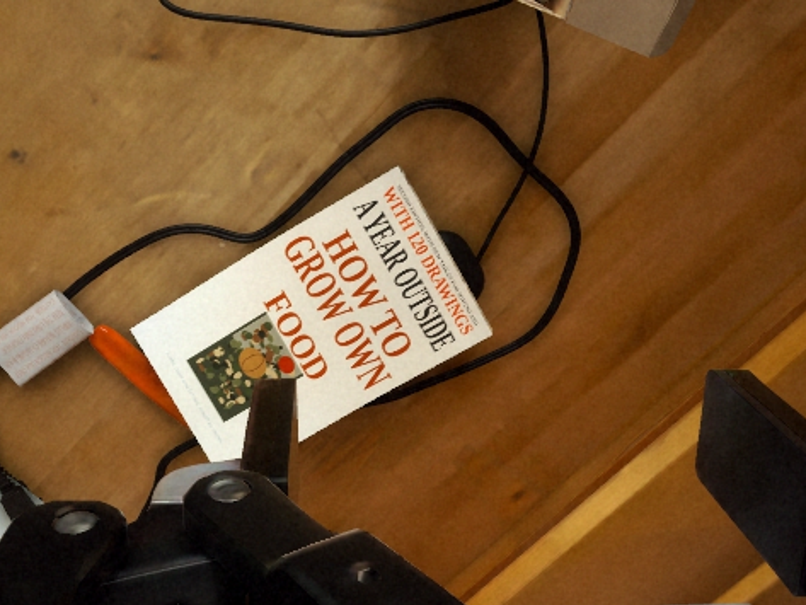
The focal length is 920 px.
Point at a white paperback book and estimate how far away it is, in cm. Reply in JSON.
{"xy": [324, 307], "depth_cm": 50.8}
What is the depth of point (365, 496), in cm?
60.9
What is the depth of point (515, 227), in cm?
53.2
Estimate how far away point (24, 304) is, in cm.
52.8
